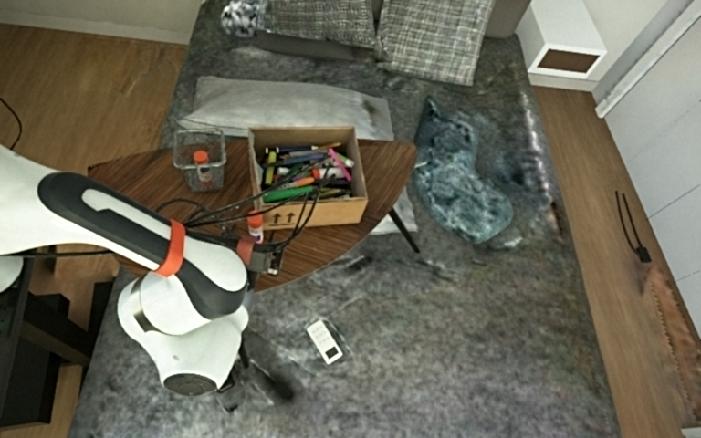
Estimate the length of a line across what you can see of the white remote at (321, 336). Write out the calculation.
True span: about 12.7 cm
Edge pixels: (313, 324), (335, 359)
Span in pixels = sqrt((335 - 313)^2 + (359 - 324)^2) = 41 px
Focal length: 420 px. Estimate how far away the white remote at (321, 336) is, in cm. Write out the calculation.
Depth = focal length * true span / span in pixels = 420 * 12.7 / 41 = 130.1 cm
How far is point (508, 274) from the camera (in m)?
1.55
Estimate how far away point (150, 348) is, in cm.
54.0
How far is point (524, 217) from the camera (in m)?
1.69
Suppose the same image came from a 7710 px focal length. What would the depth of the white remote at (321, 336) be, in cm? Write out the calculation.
Depth = focal length * true span / span in pixels = 7710 * 12.7 / 41 = 2388.2 cm
